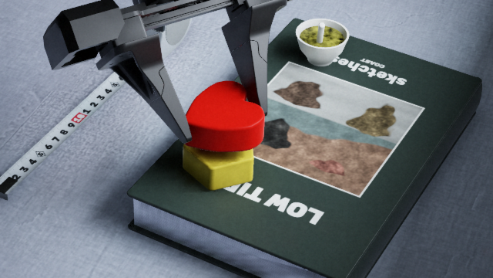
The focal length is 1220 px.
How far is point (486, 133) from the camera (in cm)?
93.1
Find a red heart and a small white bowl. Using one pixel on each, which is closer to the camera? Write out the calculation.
Red heart: at (233, 120), depth ≈ 79.4 cm
Small white bowl: at (319, 32), depth ≈ 91.4 cm
Comparison: 79.4 < 91.4
Closer: red heart
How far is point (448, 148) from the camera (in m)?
0.898
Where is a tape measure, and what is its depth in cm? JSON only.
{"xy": [33, 154], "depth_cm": 88.8}
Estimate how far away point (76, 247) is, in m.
0.820
